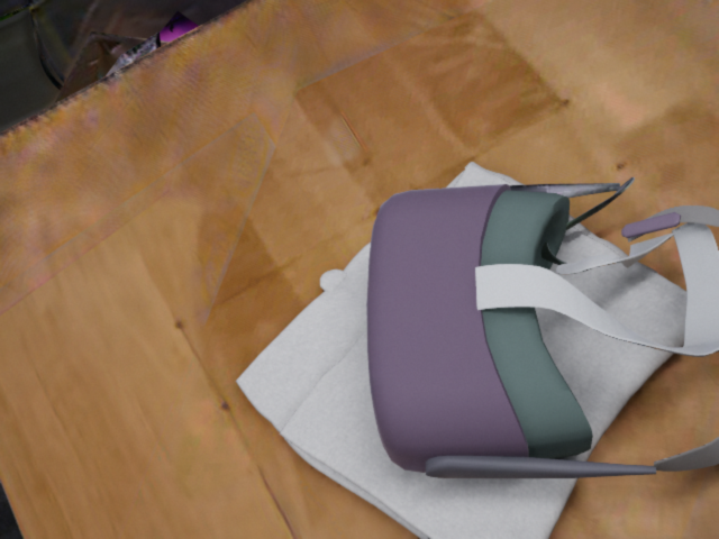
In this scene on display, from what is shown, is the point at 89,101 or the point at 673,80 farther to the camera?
the point at 89,101

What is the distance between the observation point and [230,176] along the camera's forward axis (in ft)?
2.41

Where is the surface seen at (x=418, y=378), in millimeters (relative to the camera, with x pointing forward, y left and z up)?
(530, -30, -56)

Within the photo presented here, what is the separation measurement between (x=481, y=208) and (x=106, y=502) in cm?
28.8

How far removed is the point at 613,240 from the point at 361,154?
0.607ft

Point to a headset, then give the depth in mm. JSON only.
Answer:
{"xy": [473, 382], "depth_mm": 526}

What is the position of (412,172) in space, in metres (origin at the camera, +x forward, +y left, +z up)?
(0.713, -0.037, 0.067)

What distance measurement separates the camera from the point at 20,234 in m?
0.74

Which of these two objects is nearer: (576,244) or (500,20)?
(576,244)

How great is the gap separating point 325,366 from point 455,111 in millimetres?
214

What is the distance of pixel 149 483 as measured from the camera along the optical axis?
0.63m

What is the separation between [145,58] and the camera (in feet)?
2.64

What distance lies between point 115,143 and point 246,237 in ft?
0.46

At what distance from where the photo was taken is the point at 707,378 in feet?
2.00

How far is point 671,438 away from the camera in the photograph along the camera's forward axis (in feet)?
1.95

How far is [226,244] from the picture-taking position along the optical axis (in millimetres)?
708

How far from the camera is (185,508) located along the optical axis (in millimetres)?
620

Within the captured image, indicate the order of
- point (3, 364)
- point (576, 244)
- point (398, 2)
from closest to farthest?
point (576, 244)
point (3, 364)
point (398, 2)
